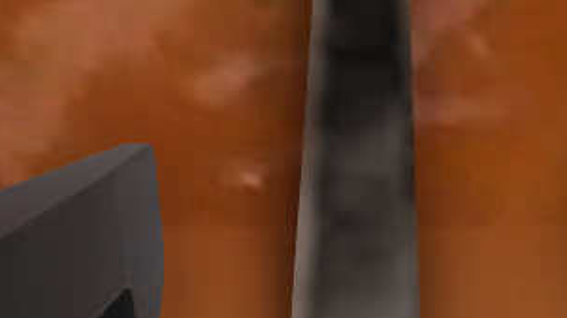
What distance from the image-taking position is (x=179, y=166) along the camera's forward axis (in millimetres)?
113

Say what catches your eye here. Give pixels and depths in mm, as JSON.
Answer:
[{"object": "metal spoon", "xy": [353, 190], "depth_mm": 102}]

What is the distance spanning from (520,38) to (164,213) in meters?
0.047

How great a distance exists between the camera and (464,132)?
0.111m

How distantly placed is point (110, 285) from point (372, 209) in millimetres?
40

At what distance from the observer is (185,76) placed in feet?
0.360

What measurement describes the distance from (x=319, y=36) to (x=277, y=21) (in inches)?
0.53

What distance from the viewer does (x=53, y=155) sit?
0.114 metres

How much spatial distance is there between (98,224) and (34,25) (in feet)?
0.162

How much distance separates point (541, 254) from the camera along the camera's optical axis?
0.378ft

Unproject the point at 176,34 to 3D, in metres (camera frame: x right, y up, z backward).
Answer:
(-0.012, 0.014, -0.108)

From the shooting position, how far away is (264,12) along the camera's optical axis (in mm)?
107

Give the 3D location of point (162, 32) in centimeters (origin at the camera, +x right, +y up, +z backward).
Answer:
(-1.4, 1.4, -10.8)

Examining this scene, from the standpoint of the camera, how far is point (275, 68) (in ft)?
0.358

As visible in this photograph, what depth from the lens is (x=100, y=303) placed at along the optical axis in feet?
0.221
